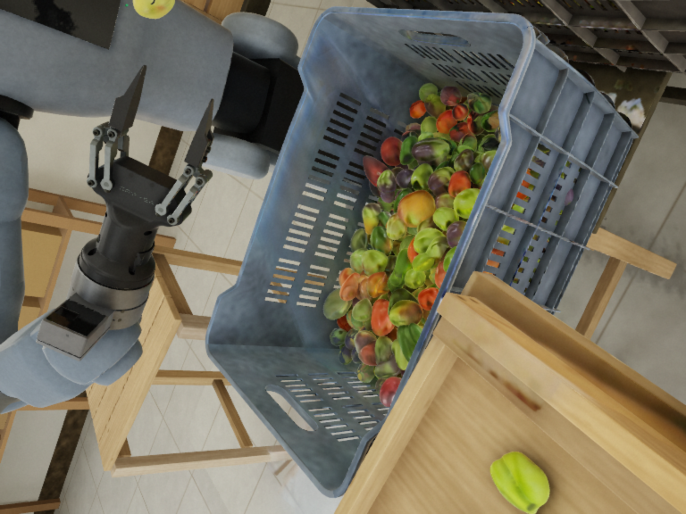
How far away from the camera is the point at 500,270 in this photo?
2.171 ft

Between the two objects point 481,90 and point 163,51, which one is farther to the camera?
point 481,90

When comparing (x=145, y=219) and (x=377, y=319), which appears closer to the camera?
(x=145, y=219)

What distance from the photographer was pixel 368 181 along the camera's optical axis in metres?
0.966

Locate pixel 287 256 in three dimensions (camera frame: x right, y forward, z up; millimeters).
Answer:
(-96, 927, 1)

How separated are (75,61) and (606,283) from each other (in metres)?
0.970

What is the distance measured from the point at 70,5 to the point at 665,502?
812 mm

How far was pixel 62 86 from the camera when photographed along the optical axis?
2.360 ft

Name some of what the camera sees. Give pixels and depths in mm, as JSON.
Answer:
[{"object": "blue crate", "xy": [242, 327], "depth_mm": 923}, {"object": "lime green pepper", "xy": [530, 478], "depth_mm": 435}, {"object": "yellow-orange pepper", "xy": [419, 205], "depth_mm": 842}]

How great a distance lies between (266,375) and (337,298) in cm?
19.9

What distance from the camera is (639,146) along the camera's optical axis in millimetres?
1275

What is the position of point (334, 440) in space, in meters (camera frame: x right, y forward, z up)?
(-0.012, 0.749, -0.256)

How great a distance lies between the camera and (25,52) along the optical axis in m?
0.680

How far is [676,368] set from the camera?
1143mm

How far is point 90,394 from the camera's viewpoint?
1.680m

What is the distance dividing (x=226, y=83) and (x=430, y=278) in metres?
0.463

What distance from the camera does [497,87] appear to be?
0.803 meters

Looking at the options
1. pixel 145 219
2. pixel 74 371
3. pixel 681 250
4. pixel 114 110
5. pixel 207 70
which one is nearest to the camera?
pixel 114 110
